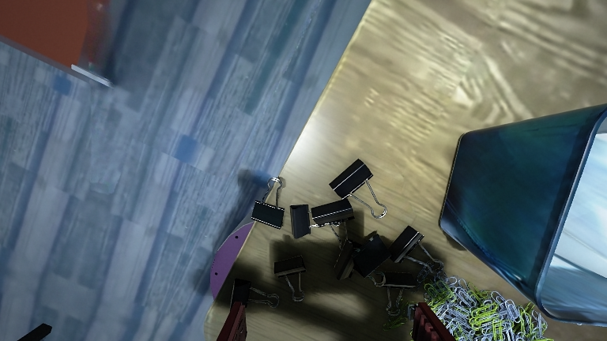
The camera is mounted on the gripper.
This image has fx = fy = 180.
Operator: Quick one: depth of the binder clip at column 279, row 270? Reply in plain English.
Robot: Seen from the camera, the binder clip at column 279, row 270 lies at a depth of 19.5 cm.
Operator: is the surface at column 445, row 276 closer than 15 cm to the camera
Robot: no
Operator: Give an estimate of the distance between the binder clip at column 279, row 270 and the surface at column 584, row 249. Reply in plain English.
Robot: Going straight from the binder clip at column 279, row 270 to the surface at column 584, row 249 covers 27.5 cm.
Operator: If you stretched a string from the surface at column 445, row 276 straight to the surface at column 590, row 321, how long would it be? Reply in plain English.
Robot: The real-world distance between the surface at column 445, row 276 and the surface at column 590, row 321 is approximately 9.8 cm.
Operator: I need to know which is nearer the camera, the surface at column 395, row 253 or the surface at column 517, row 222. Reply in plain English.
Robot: Looking at the surface at column 395, row 253 and the surface at column 517, row 222, what sits nearer the lens is the surface at column 517, row 222.
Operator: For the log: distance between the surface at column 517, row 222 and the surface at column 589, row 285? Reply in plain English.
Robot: The vector from the surface at column 517, row 222 to the surface at column 589, row 285 has a length of 9.0 cm.
